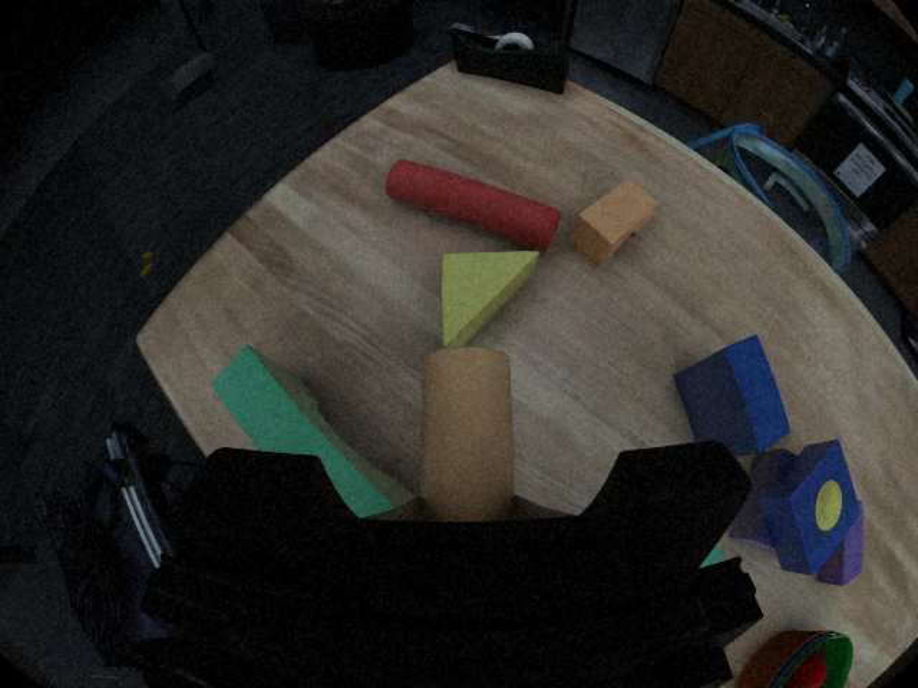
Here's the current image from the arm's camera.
Which horizontal and vertical shift centers the end effector on the yellow triangular block at 474,288 (cm)?
Answer: 0.7 centimetres right / 4.4 centimetres up
By how much, and which way, is the light orange arch block at 613,225 off to the side of the gripper (cm)?
Answer: 12.1 centimetres right
Looking at the wrist camera feed, what's the up/down separation between the light orange arch block at 613,225 and the gripper's pointing line (cm)?
Answer: 8.7 centimetres up
What is the distance that the fingertips are from the blue block at 720,390 (cm)?
Answer: 19.3 centimetres
